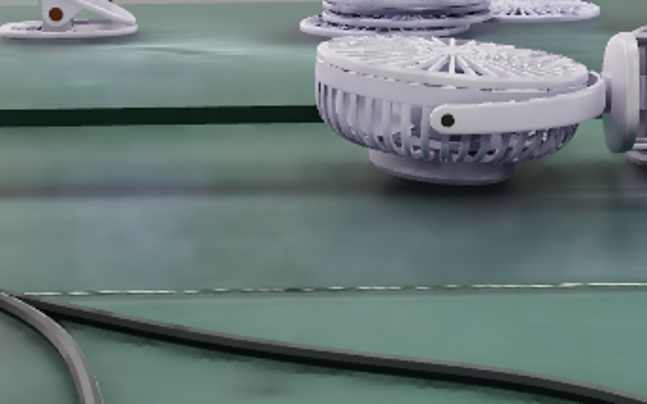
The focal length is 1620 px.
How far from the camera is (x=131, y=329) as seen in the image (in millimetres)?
584

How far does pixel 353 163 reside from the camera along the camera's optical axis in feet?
2.90

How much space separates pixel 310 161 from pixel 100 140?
0.455 feet

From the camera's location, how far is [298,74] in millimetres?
1106

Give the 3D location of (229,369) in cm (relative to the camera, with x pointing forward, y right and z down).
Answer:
(55.4, -3.2, 5.7)

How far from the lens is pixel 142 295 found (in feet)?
2.10

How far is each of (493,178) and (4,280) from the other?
0.871 feet

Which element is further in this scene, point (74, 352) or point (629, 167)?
point (629, 167)

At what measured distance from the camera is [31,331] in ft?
1.96

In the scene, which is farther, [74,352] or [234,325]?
[234,325]

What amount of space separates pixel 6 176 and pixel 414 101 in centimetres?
23.3

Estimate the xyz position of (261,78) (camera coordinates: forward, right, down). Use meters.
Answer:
(1.092, -0.042, -0.083)

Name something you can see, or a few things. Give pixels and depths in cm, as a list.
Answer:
- black cord (404,367): 53.9 cm

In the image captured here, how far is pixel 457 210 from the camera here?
2.555 ft

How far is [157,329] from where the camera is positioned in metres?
0.58

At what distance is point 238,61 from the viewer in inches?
45.88

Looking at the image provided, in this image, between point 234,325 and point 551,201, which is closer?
point 234,325

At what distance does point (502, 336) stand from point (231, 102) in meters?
0.45
